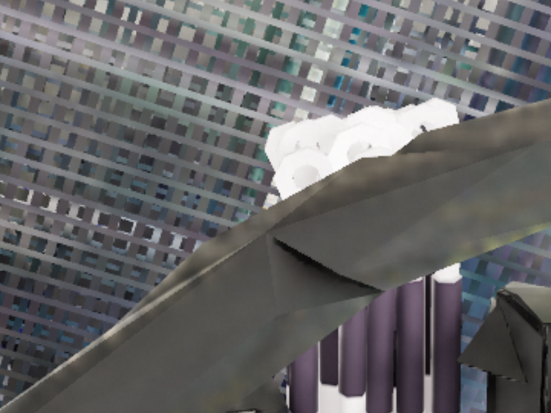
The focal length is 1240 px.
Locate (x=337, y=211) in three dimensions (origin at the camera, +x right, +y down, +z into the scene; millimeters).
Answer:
(3, 0, 52)

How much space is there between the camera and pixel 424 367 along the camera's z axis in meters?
0.182

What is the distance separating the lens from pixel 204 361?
49 millimetres

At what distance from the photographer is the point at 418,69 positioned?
255mm

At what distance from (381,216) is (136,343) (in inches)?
0.46

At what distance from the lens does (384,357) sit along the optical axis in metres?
0.179

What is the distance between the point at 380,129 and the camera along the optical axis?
167 mm

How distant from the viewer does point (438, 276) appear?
17.5 cm

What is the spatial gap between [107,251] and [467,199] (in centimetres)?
22.2

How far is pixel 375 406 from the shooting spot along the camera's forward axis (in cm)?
18.3

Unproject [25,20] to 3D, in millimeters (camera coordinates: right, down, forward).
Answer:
(-51, -38, 253)

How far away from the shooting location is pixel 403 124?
0.564 feet

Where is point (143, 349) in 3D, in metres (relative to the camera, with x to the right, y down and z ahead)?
(-0.005, 0.006, 0.049)

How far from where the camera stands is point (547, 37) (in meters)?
0.252

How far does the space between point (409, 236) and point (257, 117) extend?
20.8 centimetres
